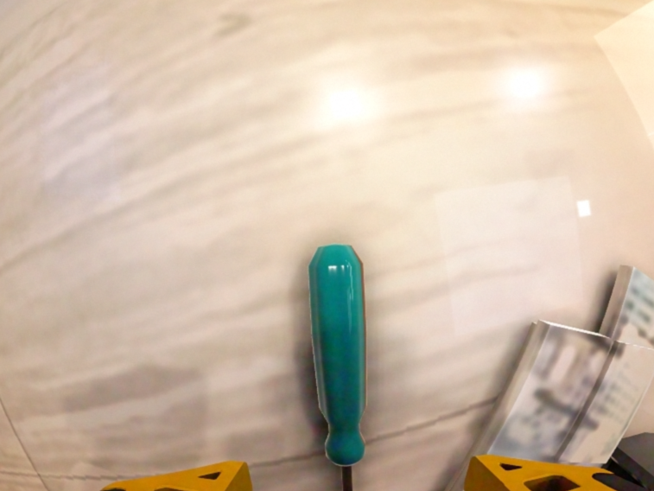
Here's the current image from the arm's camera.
Depth of the spot at (441, 480) from the viewer? Measure in meters. Digits only.
Answer:
0.144
Estimate the distance that separates the spot at (317, 346) and the teal handled screwdriver at (346, 393). Measure in meters. Digits only.
Answer:
0.022
In the actual world, the spot at (247, 46) is how far from the spot at (441, 480)? Measure in meters. Digits only.
Answer:
0.235
I need the actual distance from the spot at (373, 424) to the spot at (517, 388), not the on-screen one. Measure in meters. Digits only.
Answer:
0.068
What distance is the spot at (373, 424) from the camera at? Measure in meters. Digits only.
Answer:
0.144
What is the Euclidean distance between the spot at (271, 269) and the spot at (405, 229)? Measure in meters. Digits only.
Answer:
0.058
